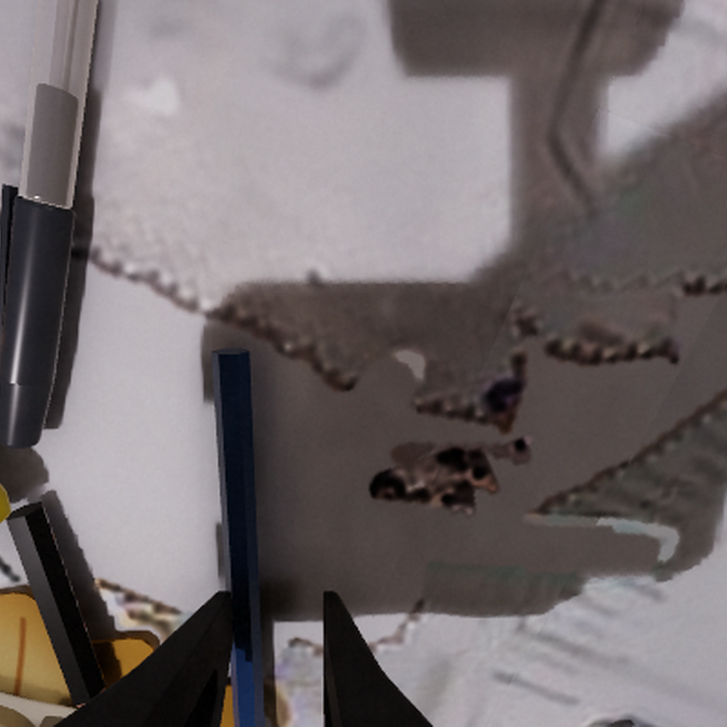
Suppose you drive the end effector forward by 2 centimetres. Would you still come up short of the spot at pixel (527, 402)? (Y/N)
N

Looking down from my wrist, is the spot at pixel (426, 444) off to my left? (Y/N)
N

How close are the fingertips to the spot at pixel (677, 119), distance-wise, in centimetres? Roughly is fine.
Something like 13 centimetres.

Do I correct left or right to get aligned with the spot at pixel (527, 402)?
Pretty sure it's right.

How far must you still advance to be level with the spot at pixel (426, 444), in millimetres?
Close to 7 millimetres.

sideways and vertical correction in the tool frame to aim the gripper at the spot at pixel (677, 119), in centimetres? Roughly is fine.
Move 8 centimetres right and 11 centimetres up.

